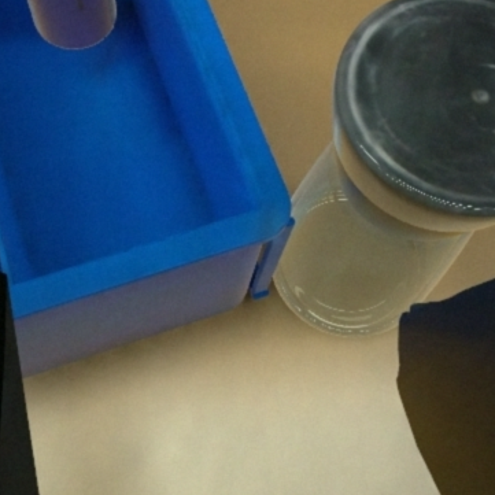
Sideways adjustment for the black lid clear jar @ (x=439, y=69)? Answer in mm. 61 millimetres to the right
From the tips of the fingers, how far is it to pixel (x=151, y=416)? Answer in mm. 171 millimetres
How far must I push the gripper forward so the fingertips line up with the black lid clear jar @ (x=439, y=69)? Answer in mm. 79 millimetres
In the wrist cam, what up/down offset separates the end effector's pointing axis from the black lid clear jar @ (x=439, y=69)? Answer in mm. 16 millimetres up
